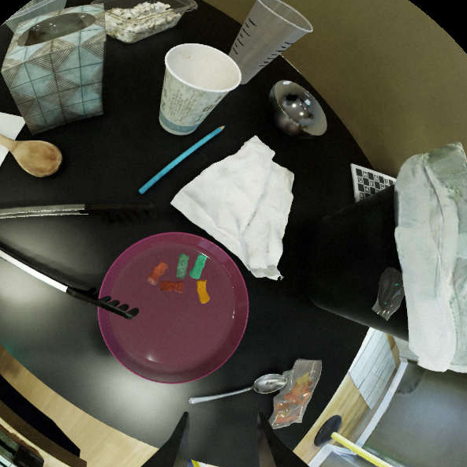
- fingers closest to the patterned tissue box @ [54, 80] or the paper cup @ [193, 99]: paper cup
- fingertip plane to the metal spoon @ [261, 382] (centimetres): 19.5
- the metal spoon @ [261, 382] sideways distance from gripper (centimetres; positive means right): +6.4
